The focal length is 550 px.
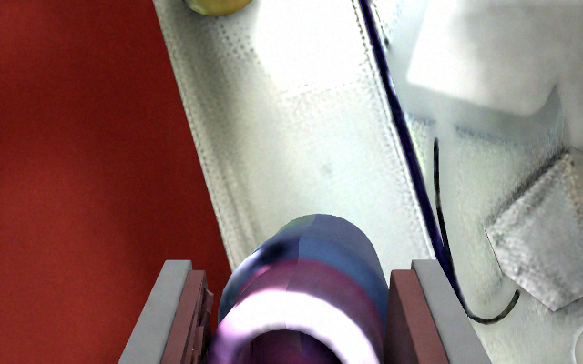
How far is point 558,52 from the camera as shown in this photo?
268 mm

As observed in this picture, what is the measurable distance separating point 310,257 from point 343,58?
204 mm

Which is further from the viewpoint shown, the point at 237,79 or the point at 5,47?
the point at 5,47

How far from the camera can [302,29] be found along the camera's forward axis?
0.927 feet

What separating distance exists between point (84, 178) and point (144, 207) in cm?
8.9

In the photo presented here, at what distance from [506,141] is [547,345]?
101 mm

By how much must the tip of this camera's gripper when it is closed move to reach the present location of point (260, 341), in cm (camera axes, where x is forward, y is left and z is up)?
(0.4, 0.6, -0.4)

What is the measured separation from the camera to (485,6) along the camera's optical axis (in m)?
0.272

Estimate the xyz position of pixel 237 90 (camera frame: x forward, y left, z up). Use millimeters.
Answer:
(286, 28, 47)

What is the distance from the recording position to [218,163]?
286mm

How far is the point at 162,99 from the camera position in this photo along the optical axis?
0.710 m

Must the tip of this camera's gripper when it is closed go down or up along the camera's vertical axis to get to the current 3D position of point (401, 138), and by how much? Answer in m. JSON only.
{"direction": "up", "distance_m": 0.042}

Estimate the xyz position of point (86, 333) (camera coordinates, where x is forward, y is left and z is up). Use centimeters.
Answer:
(71.7, 26.5, -19.7)

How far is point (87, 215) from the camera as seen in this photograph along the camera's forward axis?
71.9 centimetres

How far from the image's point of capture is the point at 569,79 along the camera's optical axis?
0.878 feet

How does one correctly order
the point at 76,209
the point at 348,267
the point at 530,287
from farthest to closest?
the point at 76,209, the point at 530,287, the point at 348,267

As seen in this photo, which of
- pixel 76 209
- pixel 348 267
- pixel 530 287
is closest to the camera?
pixel 348 267

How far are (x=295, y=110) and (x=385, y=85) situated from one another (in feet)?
0.155

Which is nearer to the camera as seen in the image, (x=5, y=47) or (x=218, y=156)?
(x=218, y=156)

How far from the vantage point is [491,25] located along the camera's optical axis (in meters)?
0.272

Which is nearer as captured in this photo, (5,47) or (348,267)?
(348,267)

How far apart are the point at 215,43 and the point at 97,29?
500mm

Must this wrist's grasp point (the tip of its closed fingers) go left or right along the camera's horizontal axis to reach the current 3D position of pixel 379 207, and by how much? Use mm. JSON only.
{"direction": "right", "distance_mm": 43}

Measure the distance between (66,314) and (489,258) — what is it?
2.005ft

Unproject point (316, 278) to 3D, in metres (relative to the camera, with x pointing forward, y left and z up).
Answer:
(0.082, -0.004, -0.014)

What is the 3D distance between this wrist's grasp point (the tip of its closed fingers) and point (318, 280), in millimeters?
7

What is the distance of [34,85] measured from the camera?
2.392ft
